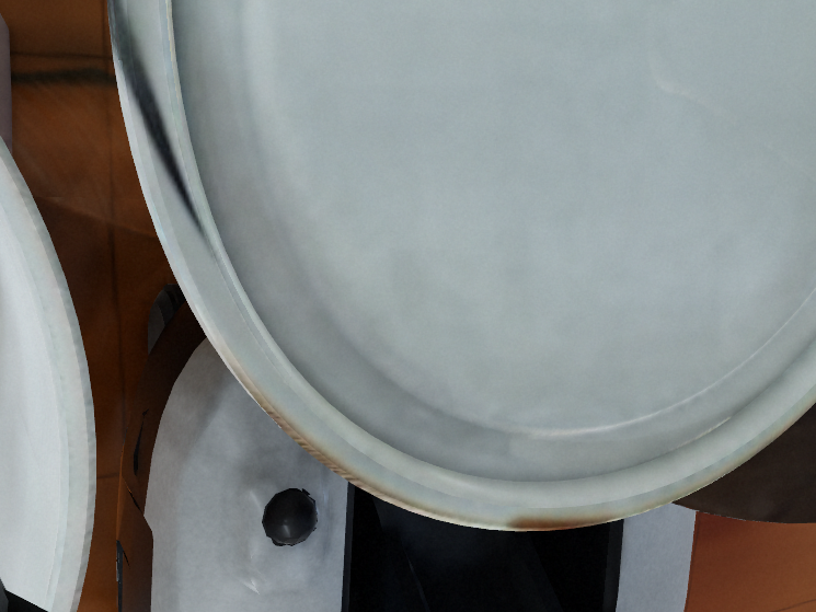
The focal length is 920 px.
What is the projected distance from the fingertips to point column 652, row 161 along the approach direction?
(A) 330 millimetres
(B) 1539 millimetres
(C) 713 millimetres
(D) 153 millimetres
Answer: D
how far away is point column 669, row 143 from the camera in this shot
(A) 629 millimetres
(B) 291 millimetres
(C) 925 millimetres
(D) 427 millimetres
Answer: B
How far does point column 297, row 255 sit from the gripper fingertips?
(A) 304 millimetres
(B) 119 millimetres
(C) 74 millimetres
(D) 190 millimetres
Answer: B
